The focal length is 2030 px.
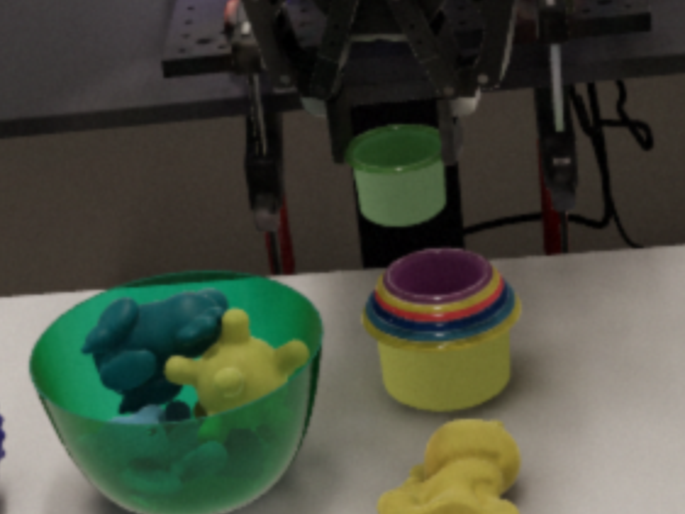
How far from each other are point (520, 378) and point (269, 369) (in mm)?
167

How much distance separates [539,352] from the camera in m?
1.152

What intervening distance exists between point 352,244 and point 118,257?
0.309 meters

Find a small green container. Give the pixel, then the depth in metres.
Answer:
(405, 154), 1.084 metres

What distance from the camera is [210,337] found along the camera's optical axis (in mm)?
1045

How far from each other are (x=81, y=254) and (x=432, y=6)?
171.9 centimetres

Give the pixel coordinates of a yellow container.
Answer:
[452, 381]

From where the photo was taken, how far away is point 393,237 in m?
1.372

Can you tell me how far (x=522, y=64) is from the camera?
1.246 metres

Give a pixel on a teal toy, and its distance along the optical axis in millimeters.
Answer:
(115, 347), 1047 millimeters

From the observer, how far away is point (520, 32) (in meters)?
1.273

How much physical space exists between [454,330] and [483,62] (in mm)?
153

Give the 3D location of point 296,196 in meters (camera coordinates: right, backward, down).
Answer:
(-0.063, -2.762, -0.083)

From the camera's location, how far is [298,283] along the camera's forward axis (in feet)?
4.107

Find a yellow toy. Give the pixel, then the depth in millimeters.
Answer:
[454,490], 984 millimeters

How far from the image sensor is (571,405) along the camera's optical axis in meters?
1.100

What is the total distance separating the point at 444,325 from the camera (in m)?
1.075

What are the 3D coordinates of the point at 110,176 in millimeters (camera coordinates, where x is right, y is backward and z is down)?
(-329, -2879, -115)
